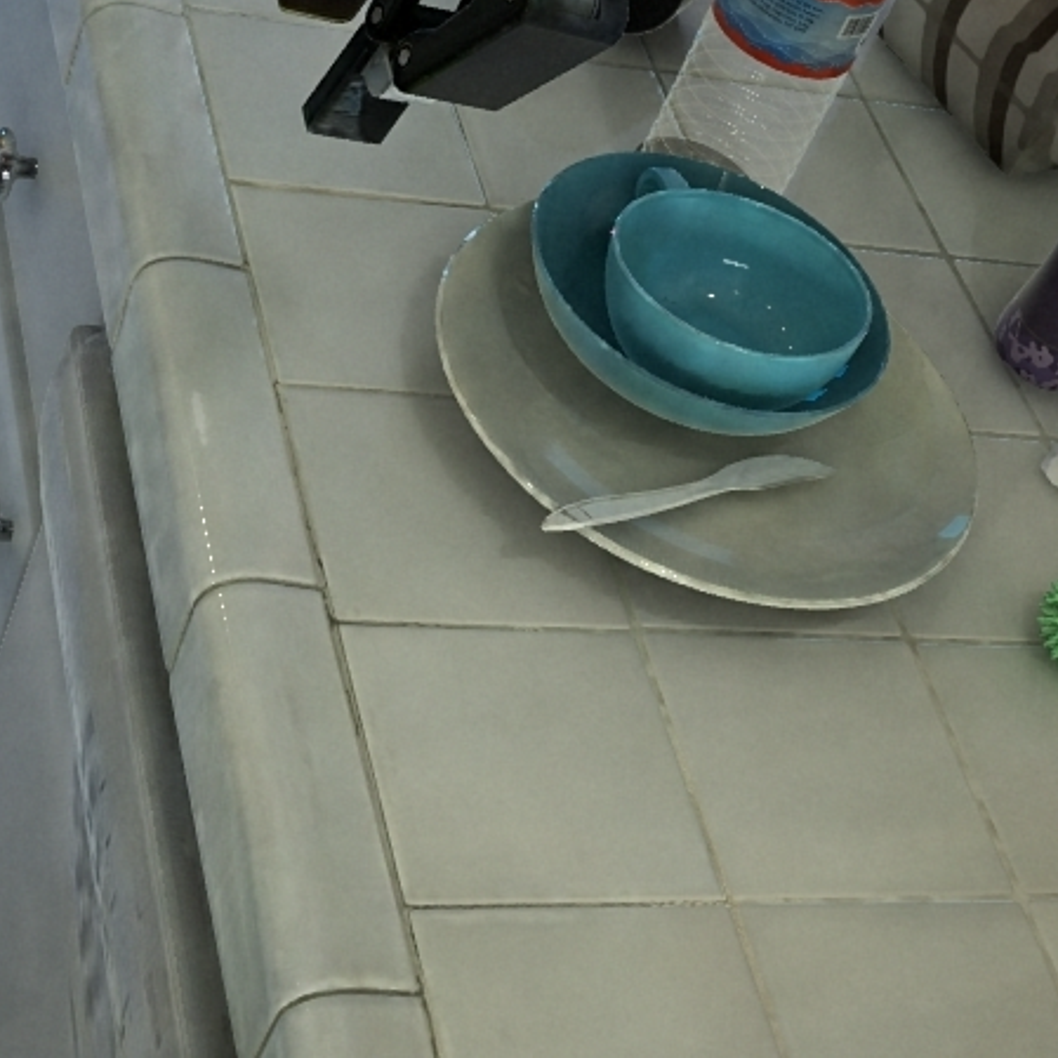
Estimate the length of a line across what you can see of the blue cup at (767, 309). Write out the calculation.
Real size ≈ 9.8 cm
Opposite edges: (607, 256), (862, 341)
Size in the image = √((862 − 607)² + (341 − 256)²) = 269 px
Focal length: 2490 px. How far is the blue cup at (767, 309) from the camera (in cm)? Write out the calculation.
Distance from the camera = focal length × real size ÷ size in the image = 2490 × 9.8 ÷ 269 = 90.7 cm
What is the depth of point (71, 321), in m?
1.065
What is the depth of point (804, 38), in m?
0.970
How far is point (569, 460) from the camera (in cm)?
90.5
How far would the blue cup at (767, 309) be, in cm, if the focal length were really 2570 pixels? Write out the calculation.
Distance from the camera = focal length × real size ÷ size in the image = 2570 × 9.8 ÷ 269 = 93.6 cm
